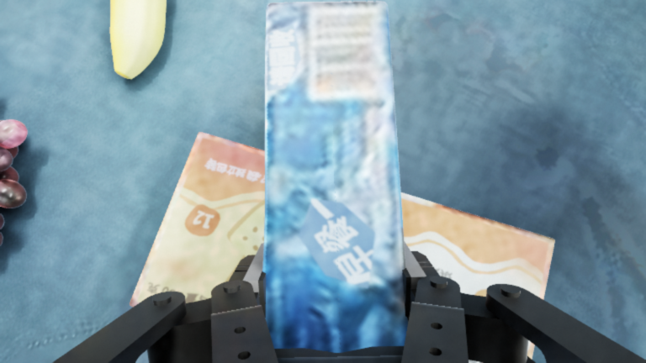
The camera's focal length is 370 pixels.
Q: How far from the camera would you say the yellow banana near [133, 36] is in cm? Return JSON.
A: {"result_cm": 23.5}
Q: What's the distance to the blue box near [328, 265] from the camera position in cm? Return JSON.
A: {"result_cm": 12.3}
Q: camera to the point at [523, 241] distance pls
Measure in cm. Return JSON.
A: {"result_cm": 19.1}
